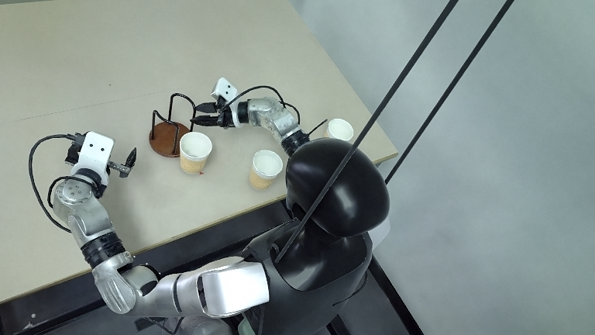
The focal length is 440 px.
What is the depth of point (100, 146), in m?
0.78
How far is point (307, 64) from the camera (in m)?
1.40
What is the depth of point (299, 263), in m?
0.65
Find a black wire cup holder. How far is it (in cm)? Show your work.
Position in the image: (164, 136)
Edge pixels: (151, 121), (192, 129)
Size in pixels = sqrt((192 - 151)^2 + (129 - 121)^2) = 42 px
Actual size: about 10.0 cm
Distance = focal length * actual size / size in pixels = 440 * 10.0 / 42 = 104.8 cm
